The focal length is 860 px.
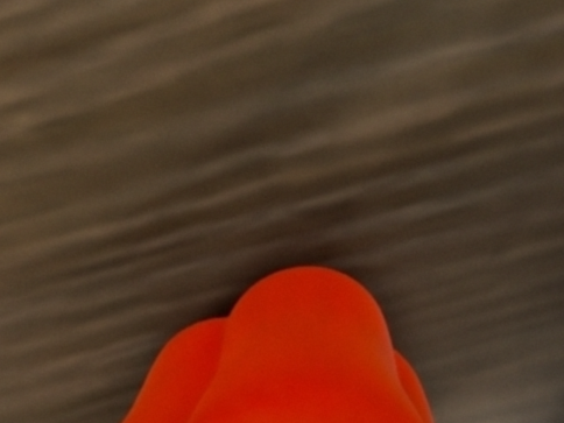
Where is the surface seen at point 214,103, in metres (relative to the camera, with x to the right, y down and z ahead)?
(-0.009, -0.015, 0.123)

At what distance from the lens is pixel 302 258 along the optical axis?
0.13 meters

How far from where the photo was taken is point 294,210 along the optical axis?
128 mm

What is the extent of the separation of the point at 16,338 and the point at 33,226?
2.0 cm

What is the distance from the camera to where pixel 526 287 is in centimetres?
13.3

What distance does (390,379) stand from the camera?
9.3 cm

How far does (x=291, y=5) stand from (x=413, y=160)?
0.091 feet

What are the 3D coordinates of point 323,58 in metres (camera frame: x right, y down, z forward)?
(0.006, -0.021, 0.121)

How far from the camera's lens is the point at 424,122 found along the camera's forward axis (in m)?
0.12

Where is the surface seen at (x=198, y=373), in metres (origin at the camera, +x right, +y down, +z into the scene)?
(-0.011, 0.021, 0.110)

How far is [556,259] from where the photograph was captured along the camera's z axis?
13.2 cm

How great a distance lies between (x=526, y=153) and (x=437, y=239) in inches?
0.70

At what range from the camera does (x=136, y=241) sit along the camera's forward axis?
0.425ft

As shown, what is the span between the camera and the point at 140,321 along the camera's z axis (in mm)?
134

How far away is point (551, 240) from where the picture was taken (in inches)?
5.15

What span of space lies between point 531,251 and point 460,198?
0.047ft

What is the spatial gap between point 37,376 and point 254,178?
0.161ft
